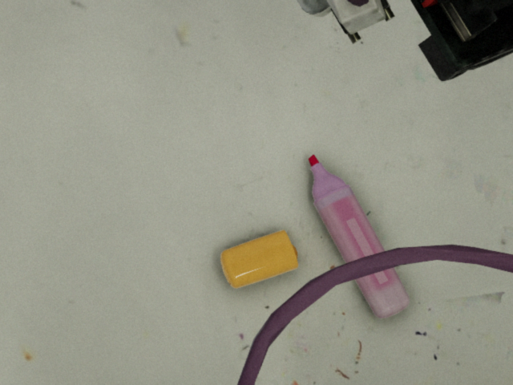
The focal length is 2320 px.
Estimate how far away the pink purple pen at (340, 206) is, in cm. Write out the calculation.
Real span ~ 2.4 cm
Endpoints: (321, 217), (356, 198)
Span in pixels = sqrt((356 - 321)**2 + (217 - 198)**2) = 40 px
Depth = focal length * real span / span in pixels = 2320 * 2.4 / 40 = 139.2 cm
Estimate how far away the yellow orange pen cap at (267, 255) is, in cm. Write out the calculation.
Real span ~ 4.4 cm
Endpoints: (222, 271), (294, 247)
Span in pixels = sqrt((294 - 222)**2 + (271 - 247)**2) = 76 px
Depth = focal length * real span / span in pixels = 2320 * 4.4 / 76 = 134.3 cm
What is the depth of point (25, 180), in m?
1.35
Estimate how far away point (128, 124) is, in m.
1.36
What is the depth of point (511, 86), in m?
1.39
